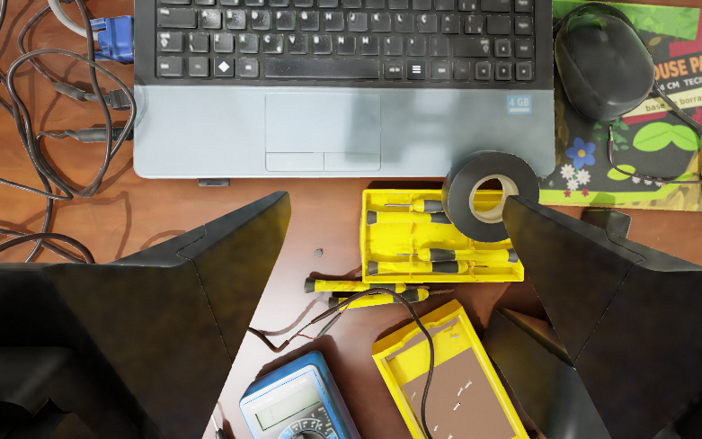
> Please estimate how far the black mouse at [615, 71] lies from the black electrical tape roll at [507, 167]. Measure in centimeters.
12.8
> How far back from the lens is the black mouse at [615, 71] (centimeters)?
18.7
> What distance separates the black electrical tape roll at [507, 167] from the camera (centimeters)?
18.9
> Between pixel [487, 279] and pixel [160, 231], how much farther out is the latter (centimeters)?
3.5
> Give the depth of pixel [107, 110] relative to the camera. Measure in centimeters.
22.1
